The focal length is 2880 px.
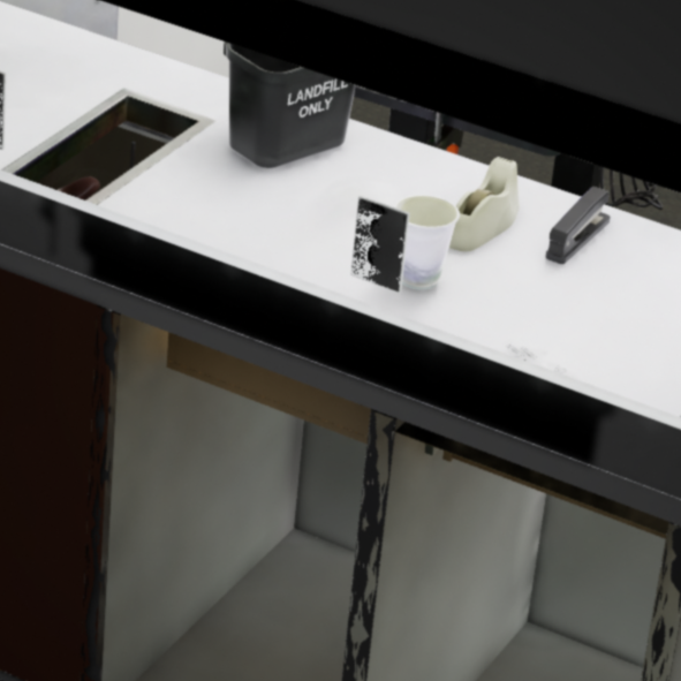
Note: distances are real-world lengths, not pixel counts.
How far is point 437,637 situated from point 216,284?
70.5cm

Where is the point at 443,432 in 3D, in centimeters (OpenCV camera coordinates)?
(13.2, 11.8, 369.7)

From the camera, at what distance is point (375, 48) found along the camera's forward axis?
11.438 feet

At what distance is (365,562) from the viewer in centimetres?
386.2

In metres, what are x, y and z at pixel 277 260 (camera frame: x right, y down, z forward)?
(-0.087, -0.109, 3.962)

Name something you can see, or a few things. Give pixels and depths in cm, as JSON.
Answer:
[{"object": "tape dispenser", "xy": [496, 205], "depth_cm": 404.2}, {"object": "black stapler", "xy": [575, 225], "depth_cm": 401.4}]

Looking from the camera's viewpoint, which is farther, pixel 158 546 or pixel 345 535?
pixel 345 535

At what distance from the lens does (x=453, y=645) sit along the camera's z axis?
4.25m

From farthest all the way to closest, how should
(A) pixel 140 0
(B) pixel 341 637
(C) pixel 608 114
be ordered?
(B) pixel 341 637 > (A) pixel 140 0 > (C) pixel 608 114

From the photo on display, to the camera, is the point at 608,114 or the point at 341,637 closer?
the point at 608,114

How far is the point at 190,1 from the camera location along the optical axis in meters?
3.59

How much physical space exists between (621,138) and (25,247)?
941mm

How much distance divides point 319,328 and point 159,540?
0.65m

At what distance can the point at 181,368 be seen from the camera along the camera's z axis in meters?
4.01

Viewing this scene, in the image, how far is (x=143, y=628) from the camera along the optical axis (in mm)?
4293

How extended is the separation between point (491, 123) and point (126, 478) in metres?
0.91

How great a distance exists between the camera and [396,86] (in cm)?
349.5

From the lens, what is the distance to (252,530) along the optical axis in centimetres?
454.3
